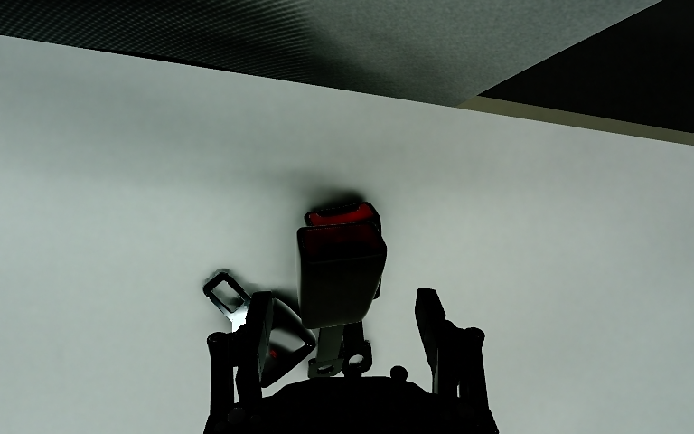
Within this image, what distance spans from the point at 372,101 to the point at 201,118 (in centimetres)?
11.1

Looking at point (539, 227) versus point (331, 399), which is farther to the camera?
point (539, 227)

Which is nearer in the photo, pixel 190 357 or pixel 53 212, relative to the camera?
pixel 53 212

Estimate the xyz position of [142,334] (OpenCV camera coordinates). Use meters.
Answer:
(-0.148, 0.085, 0.268)

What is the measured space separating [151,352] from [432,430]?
0.237 m

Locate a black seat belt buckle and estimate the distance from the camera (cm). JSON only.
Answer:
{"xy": [337, 295], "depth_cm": 22.3}

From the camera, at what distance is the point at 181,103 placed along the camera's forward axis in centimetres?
22.3

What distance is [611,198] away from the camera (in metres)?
0.335

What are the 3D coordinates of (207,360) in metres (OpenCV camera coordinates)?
(-0.108, 0.111, 0.288)

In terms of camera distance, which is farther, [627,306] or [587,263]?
[627,306]

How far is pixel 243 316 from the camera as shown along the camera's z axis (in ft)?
0.879

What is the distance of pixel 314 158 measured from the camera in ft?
0.837

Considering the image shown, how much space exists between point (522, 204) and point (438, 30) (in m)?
0.165

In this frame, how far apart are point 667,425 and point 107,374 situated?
66.5 cm

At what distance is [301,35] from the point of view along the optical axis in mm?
259

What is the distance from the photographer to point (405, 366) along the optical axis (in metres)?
0.342

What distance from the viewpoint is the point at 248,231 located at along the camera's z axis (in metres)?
0.261

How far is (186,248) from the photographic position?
254 mm
